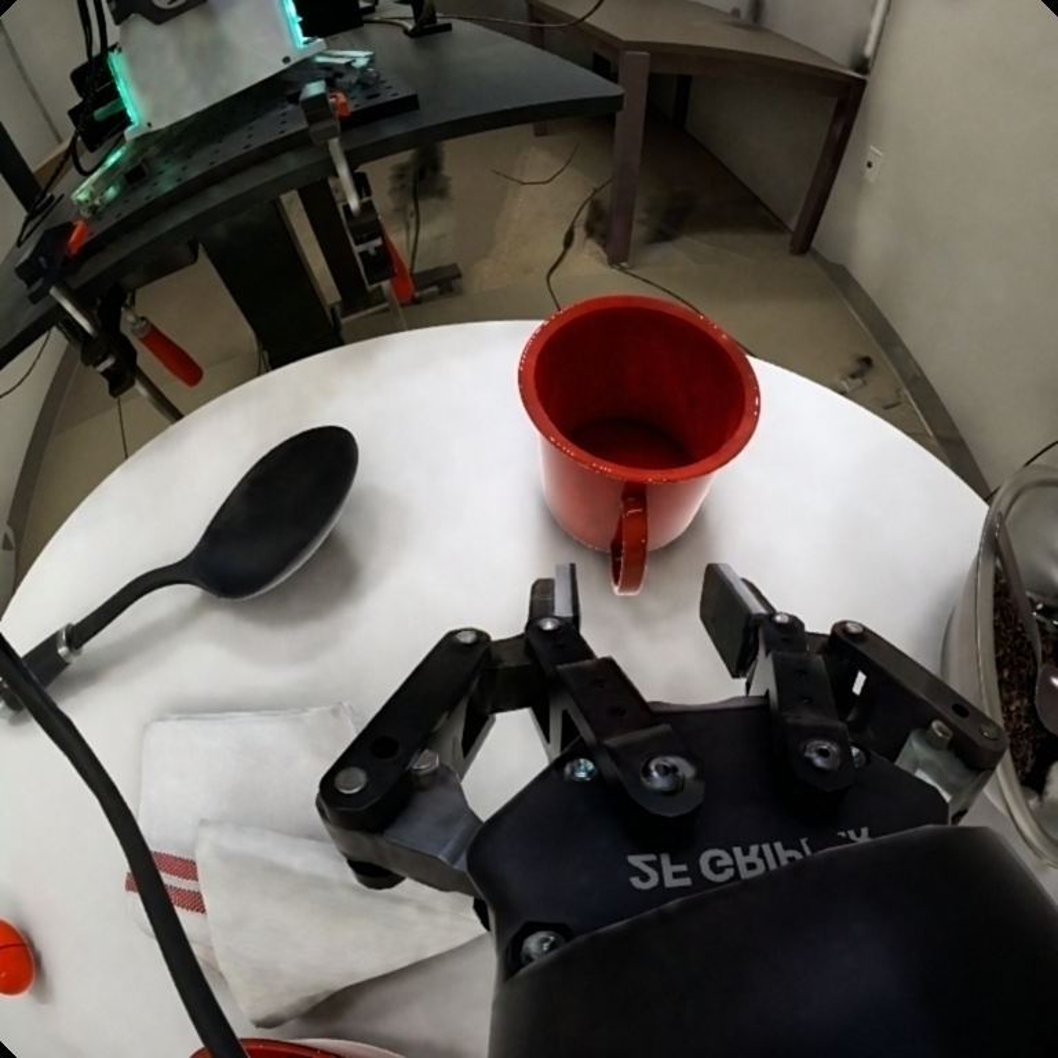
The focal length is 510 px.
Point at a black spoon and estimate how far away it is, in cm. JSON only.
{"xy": [255, 522], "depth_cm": 24.6}
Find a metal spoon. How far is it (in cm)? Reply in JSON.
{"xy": [1042, 686], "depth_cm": 17.1}
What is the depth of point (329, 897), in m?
0.132
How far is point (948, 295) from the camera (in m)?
0.891
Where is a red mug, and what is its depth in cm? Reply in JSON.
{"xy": [605, 400], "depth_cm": 25.0}
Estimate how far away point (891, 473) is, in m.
0.247
